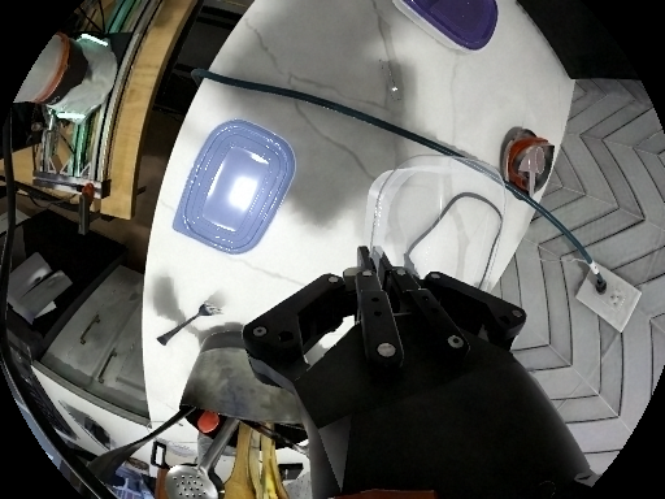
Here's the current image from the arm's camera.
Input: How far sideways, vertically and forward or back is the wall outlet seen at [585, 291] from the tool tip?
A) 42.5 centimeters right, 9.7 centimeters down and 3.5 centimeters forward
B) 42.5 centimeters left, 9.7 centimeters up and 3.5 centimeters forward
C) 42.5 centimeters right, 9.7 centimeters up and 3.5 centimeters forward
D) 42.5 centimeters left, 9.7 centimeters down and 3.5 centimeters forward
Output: A) 42.5 centimeters right, 9.7 centimeters down and 3.5 centimeters forward
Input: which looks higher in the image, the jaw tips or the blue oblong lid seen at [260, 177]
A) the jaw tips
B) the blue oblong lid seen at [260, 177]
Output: B) the blue oblong lid seen at [260, 177]
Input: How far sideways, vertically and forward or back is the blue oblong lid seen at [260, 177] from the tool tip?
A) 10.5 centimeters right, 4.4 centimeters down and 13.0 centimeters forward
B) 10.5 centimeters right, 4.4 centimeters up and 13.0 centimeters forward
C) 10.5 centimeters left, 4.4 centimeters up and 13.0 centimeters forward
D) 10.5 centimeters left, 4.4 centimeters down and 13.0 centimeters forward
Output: C) 10.5 centimeters left, 4.4 centimeters up and 13.0 centimeters forward
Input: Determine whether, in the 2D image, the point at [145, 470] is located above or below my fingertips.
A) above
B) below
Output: B) below
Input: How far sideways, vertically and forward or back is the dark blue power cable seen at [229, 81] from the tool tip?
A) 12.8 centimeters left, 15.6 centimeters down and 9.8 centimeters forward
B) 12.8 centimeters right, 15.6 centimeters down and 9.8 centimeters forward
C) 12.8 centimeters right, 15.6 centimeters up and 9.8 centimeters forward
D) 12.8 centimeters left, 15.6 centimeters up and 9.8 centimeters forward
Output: D) 12.8 centimeters left, 15.6 centimeters up and 9.8 centimeters forward
